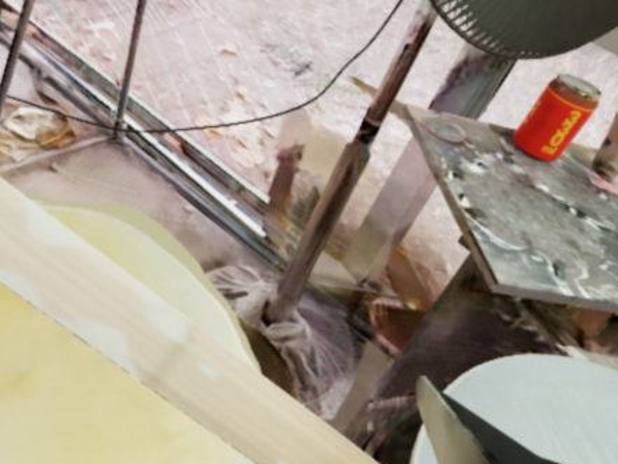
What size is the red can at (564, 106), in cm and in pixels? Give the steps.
Physical span ≈ 11.6 cm
Edges: (530, 156), (583, 79)
Span in pixels = √((583 - 530)² + (156 - 79)²) = 93 px
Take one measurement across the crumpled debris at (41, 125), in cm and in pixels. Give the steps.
Physical span ≈ 22.4 cm
Edges: (11, 113), (76, 139)
Span in pixels = √((76 - 11)² + (139 - 113)²) = 70 px
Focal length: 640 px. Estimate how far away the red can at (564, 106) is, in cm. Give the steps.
Distance = focal length · physical span / span in pixels = 640 · 11.6 / 93 = 79.8 cm
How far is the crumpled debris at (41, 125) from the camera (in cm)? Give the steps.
Distance = focal length · physical span / span in pixels = 640 · 22.4 / 70 = 204.8 cm
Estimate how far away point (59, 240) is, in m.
0.199
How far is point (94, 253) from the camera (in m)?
0.203
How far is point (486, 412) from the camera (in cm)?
47.5
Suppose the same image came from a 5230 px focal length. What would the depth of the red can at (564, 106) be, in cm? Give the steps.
Distance = focal length · physical span / span in pixels = 5230 · 11.6 / 93 = 652.3 cm
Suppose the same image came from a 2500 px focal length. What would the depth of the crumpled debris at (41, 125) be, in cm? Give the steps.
Distance = focal length · physical span / span in pixels = 2500 · 22.4 / 70 = 800.0 cm
